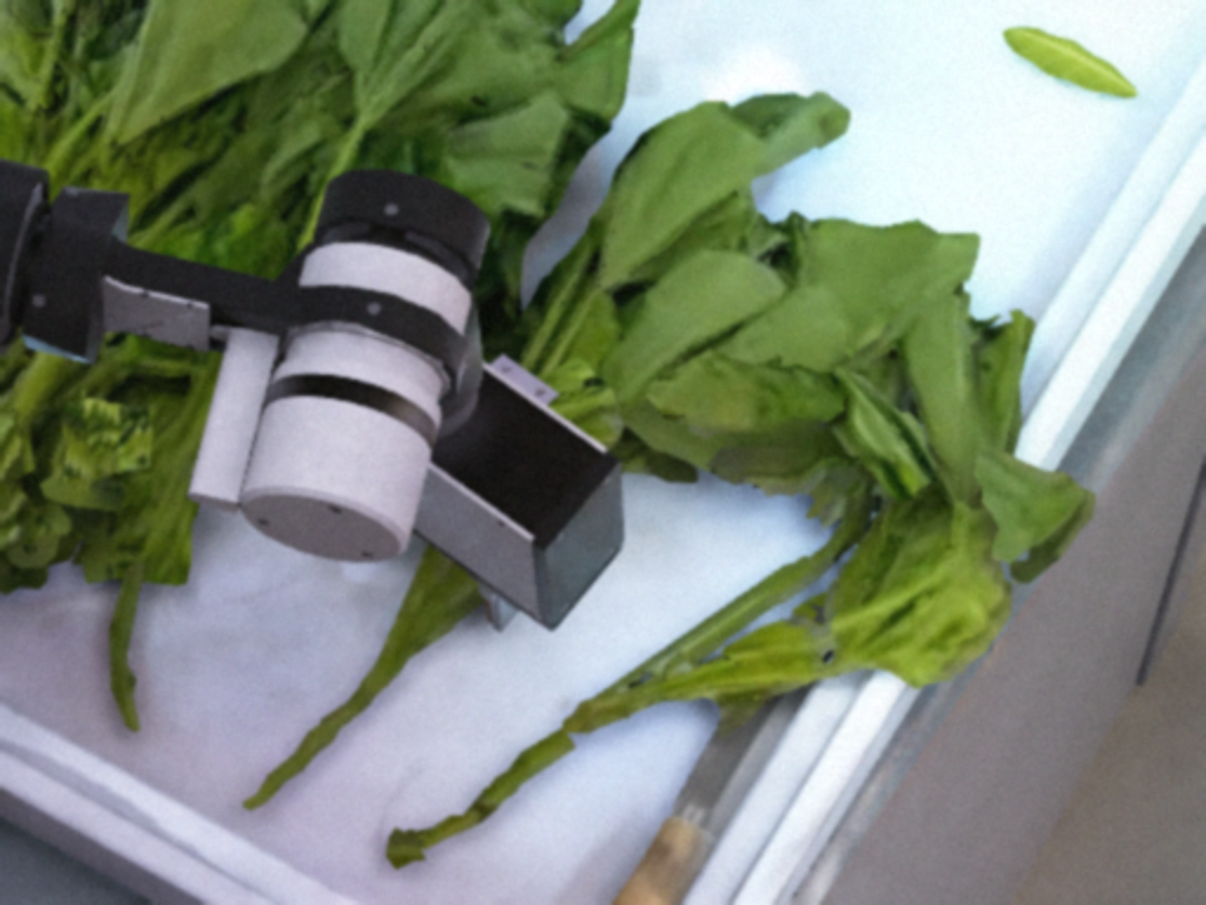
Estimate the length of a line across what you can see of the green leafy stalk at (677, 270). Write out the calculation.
Real size ≈ 14.9 cm
Opposite edges: (672, 482), (681, 110)
Size in pixels = sqrt((681 - 672)^2 + (482 - 110)^2) = 372 px
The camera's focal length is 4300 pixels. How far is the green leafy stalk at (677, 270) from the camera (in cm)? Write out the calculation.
Distance = focal length * real size / size in pixels = 4300 * 14.9 / 372 = 172.2 cm
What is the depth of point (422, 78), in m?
1.666
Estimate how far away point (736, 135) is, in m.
1.724
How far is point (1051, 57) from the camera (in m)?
1.779
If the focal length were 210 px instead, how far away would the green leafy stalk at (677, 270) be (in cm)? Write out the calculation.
Distance = focal length * real size / size in pixels = 210 * 14.9 / 372 = 8.4 cm
